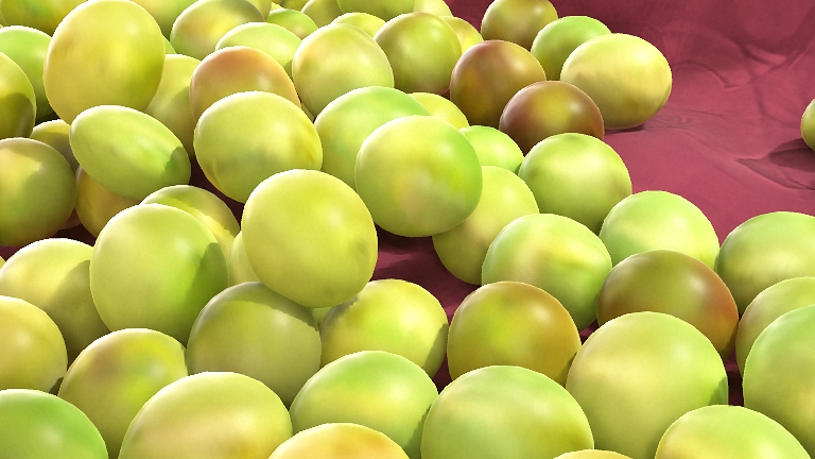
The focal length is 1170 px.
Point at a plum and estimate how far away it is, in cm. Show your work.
Location: (629, 81)
Endpoints: (587, 41), (655, 114)
Span in pixels = sqrt((655 - 587)^2 + (114 - 41)^2) = 100 px
Real span: about 3.4 cm
Depth = focal length * real span / span in pixels = 1170 * 3.4 / 100 = 39.8 cm
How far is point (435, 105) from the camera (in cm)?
36.8
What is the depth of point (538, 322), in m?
0.259
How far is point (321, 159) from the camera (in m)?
0.317
